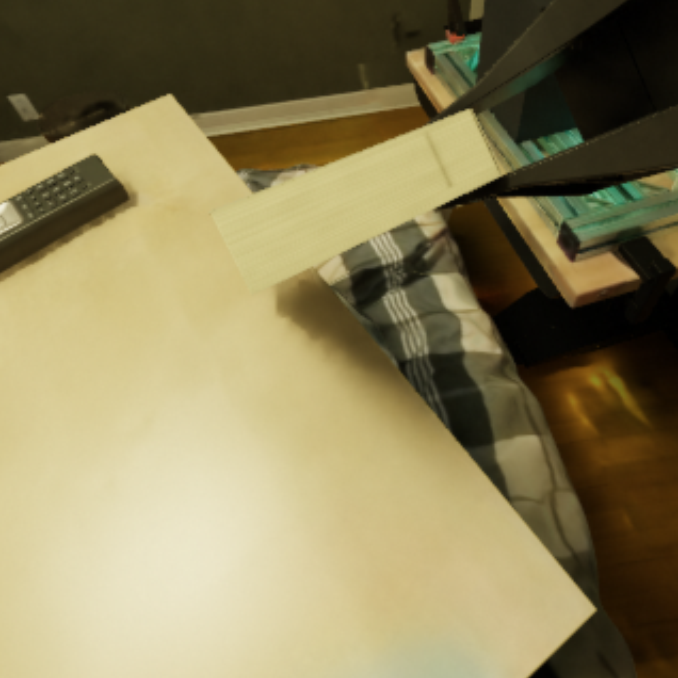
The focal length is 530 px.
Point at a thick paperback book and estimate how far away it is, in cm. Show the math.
Location: (365, 210)
Edge pixels: (230, 253), (485, 137)
Span in the image = √((485 − 230)² + (253 − 137)²) = 280 px
Actual span ≈ 10.5 cm
Distance from the camera = focal length × actual span ÷ span in the image = 530 × 10.5 ÷ 280 = 19.9 cm
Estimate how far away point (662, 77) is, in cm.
18.8
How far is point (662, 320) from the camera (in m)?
1.421
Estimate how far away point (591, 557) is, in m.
0.707
